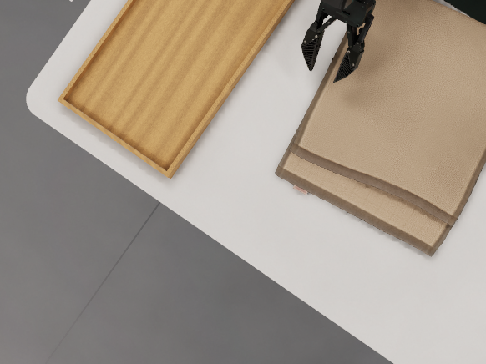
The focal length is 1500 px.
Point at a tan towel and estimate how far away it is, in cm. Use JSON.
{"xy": [453, 78], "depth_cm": 274.1}
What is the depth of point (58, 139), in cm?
363.2
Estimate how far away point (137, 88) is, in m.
2.804
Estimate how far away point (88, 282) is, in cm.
356.0
